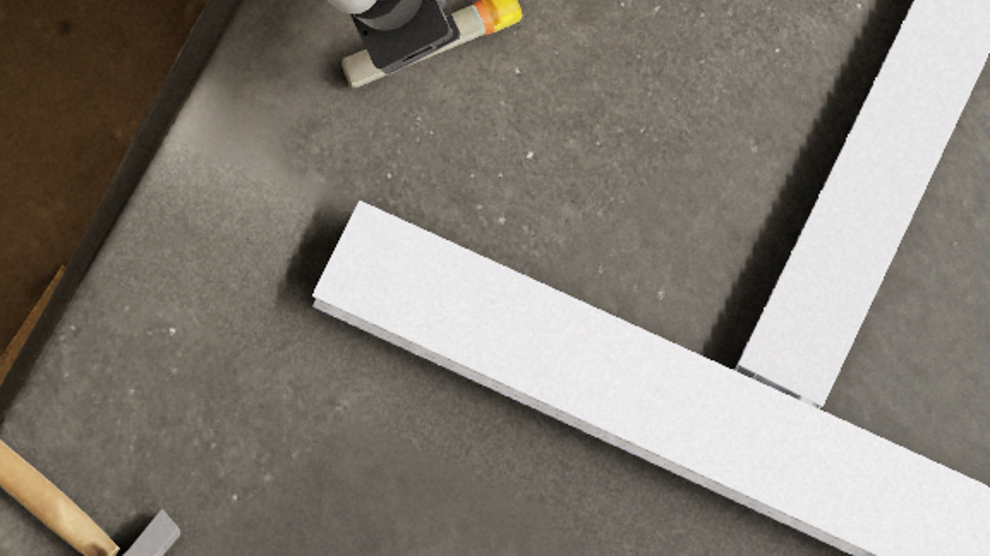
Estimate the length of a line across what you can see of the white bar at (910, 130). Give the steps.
True size ≈ 7.2 cm
Edges: (861, 107), (944, 147)
Size in pixels = √((944 − 861)² + (147 − 107)²) = 92 px
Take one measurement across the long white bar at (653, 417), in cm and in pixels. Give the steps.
True size ≈ 9.1 cm
Edges: (636, 456), (685, 348)
Size in pixels = √((685 − 636)² + (456 − 348)²) = 119 px
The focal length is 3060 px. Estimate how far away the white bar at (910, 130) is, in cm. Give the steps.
Distance = focal length × true size / size in pixels = 3060 × 7.2 / 92 = 239.5 cm
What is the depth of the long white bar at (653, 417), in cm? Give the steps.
Distance = focal length × true size / size in pixels = 3060 × 9.1 / 119 = 234.0 cm
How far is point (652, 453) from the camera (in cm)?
236.5
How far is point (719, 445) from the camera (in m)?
2.34
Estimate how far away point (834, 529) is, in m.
2.32
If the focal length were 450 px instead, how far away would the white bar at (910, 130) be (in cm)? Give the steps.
Distance = focal length × true size / size in pixels = 450 × 7.2 / 92 = 35.2 cm
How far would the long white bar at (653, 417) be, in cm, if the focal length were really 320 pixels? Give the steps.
Distance = focal length × true size / size in pixels = 320 × 9.1 / 119 = 24.5 cm
